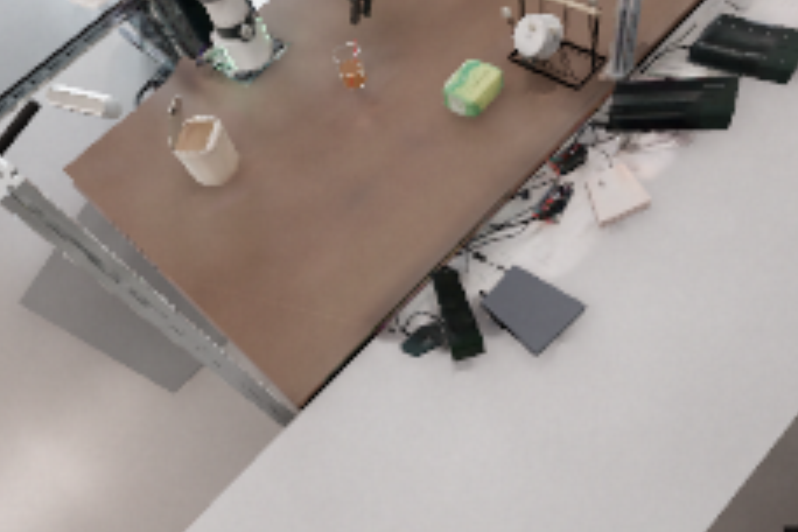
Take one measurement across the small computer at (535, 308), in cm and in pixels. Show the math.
Actual size ≈ 18.4 cm
Opposite edges: (501, 276), (561, 332)
Size in pixels = √((561 − 501)² + (332 − 276)²) = 82 px
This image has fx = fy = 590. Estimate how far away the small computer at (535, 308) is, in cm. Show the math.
Distance from the camera = focal length × actual size ÷ size in pixels = 590 × 18.4 ÷ 82 = 132.4 cm
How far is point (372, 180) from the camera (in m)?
1.530
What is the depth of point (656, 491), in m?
1.075
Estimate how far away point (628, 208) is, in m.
1.298
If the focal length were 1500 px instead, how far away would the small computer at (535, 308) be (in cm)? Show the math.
Distance from the camera = focal length × actual size ÷ size in pixels = 1500 × 18.4 ÷ 82 = 336.6 cm
